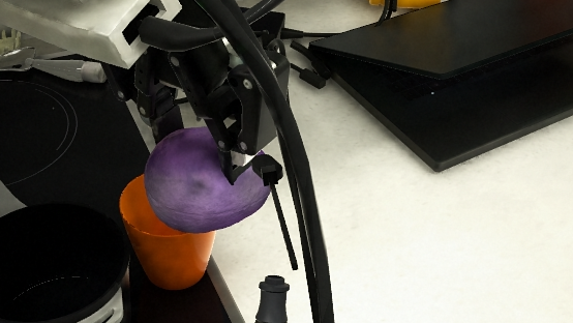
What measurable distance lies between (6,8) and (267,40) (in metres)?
0.479

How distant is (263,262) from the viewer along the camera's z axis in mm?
655

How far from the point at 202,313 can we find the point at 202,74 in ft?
0.812

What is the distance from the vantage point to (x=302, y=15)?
3.188ft

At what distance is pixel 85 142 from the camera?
2.488ft

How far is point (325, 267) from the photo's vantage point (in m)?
0.235

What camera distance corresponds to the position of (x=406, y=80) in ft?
2.768

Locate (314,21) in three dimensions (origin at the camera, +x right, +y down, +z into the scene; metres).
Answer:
(0.036, -0.176, 0.962)

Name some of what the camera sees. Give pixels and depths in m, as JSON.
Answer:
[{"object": "purple toy", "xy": [205, 196], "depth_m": 0.468}, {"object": "laptop", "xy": [491, 45], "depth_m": 0.756}, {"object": "black pot", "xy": [50, 281], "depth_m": 0.620}]

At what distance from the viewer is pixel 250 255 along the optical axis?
2.169 feet

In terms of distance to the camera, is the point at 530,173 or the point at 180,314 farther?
the point at 530,173

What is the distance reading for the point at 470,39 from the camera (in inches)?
30.98

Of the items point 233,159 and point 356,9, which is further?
point 356,9

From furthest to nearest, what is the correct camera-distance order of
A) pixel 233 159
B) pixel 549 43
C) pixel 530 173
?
1. pixel 549 43
2. pixel 530 173
3. pixel 233 159

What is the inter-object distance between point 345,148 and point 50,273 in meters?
0.315

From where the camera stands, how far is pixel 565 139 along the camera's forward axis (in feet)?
2.635

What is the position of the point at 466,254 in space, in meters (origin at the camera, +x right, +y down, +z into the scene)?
(0.160, 0.082, 0.673)
